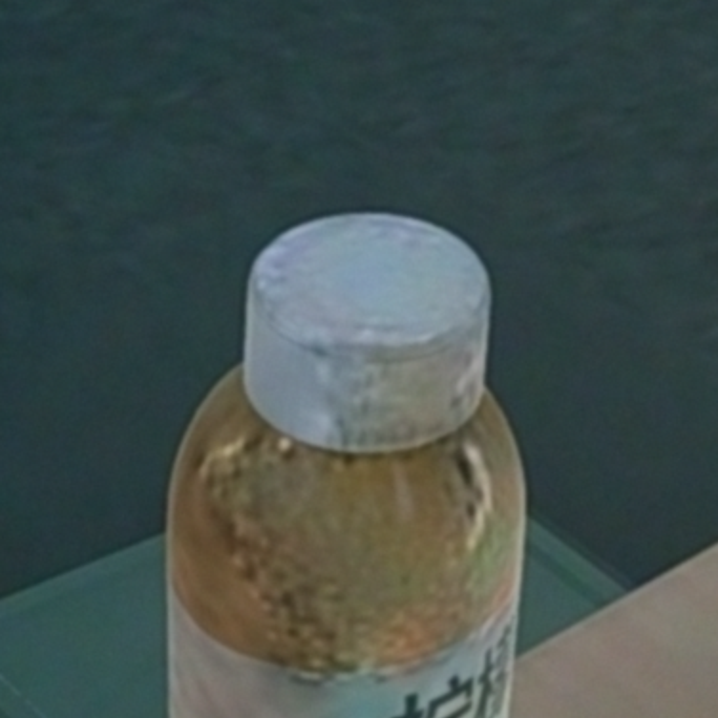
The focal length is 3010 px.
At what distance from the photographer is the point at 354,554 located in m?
0.486

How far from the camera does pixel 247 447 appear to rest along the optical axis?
49.2cm

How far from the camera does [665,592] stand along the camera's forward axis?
27.54 inches

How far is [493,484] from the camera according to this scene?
1.640ft

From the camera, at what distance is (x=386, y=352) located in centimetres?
47.4

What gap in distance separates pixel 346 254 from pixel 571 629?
0.715ft

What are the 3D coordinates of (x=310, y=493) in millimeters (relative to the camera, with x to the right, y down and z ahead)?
(-8, 22, 487)

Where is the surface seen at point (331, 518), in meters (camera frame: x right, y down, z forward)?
(-0.004, 0.026, 0.486)

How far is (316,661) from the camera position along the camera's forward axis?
0.495 metres

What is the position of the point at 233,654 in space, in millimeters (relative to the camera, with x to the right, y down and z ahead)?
(-21, 49, 501)

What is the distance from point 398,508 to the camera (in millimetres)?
488

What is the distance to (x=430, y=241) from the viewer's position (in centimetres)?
49.6

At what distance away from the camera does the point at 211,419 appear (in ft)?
1.651
